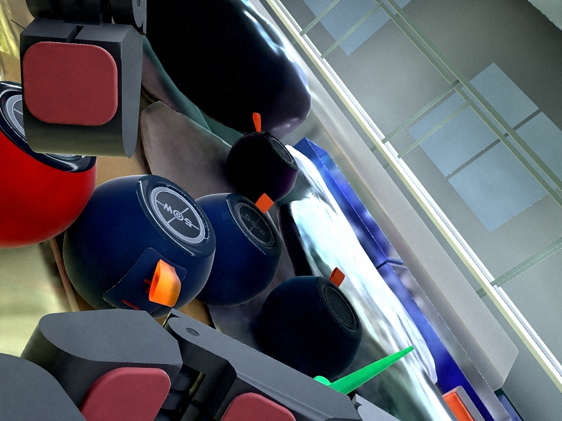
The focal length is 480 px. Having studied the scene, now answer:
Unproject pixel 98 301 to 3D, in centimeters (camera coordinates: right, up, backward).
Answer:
(-14.9, -7.5, -39.1)

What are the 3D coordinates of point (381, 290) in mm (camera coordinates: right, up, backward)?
(190, -151, -901)

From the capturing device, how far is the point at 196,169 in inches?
29.83

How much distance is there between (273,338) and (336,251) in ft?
0.955

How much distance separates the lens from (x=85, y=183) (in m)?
0.378

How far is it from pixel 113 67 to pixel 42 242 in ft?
0.985

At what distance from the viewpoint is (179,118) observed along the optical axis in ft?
2.695

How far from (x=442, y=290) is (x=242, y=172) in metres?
1.229

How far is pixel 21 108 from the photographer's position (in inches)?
14.23

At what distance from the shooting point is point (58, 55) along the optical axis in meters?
0.179

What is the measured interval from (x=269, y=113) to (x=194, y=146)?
6.84 inches

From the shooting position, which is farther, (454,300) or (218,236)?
(454,300)

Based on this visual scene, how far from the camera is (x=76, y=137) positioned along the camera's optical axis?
18.9cm

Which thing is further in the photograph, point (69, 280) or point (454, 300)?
point (454, 300)

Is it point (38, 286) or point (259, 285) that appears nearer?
point (38, 286)

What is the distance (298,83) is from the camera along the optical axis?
934 mm

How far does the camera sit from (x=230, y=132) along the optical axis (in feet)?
3.392
